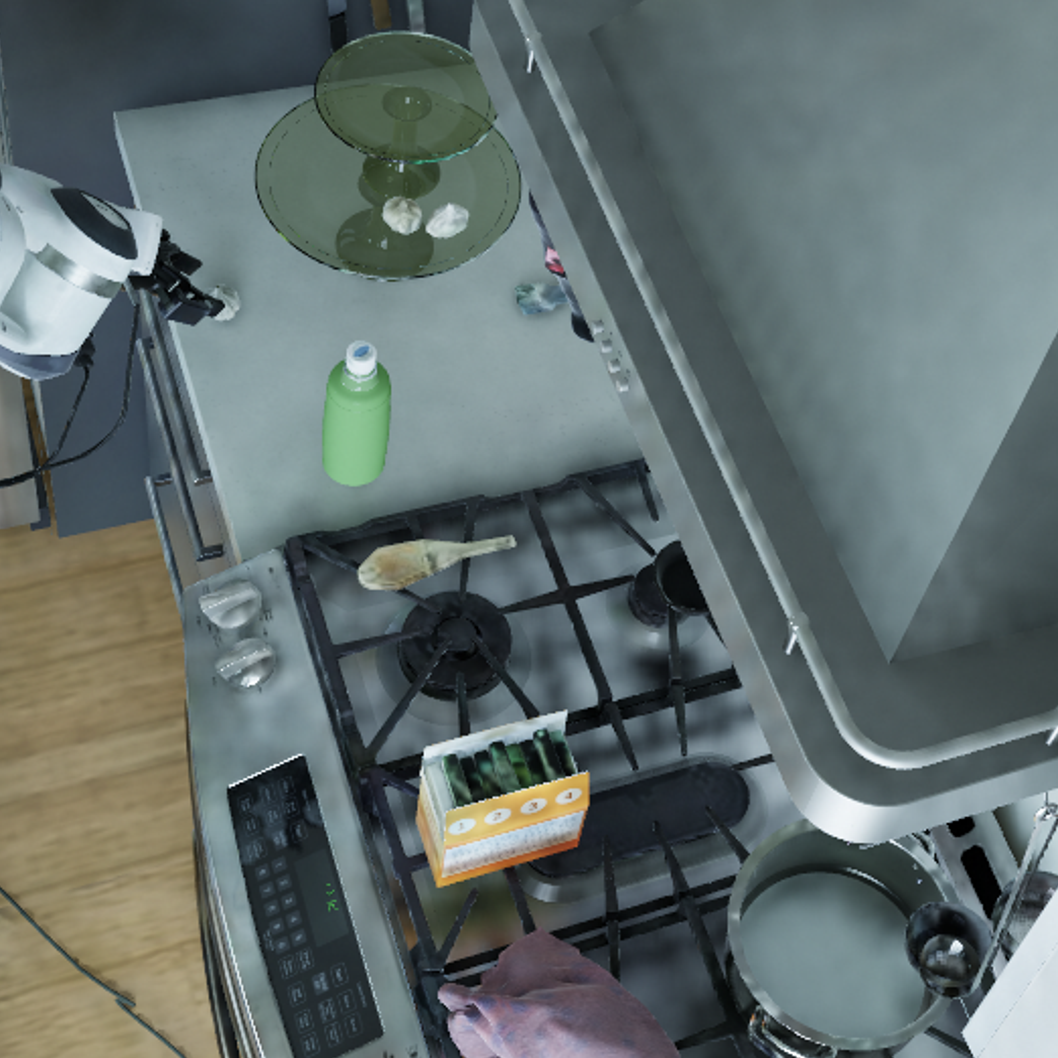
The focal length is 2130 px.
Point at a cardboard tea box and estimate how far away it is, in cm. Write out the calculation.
Position in the image: (465, 854)
Endpoints: (419, 834), (583, 826)
Size in pixels = sqrt((583 - 419)**2 + (834 - 826)**2) = 164 px
Physical size ~ 15.4 cm
Distance = focal length * physical size / size in pixels = 2130 * 15.4 / 164 = 200.0 cm
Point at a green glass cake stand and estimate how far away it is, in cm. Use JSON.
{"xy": [448, 104], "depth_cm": 239.2}
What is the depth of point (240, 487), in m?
2.29
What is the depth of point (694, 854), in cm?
213.4
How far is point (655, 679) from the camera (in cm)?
226.1
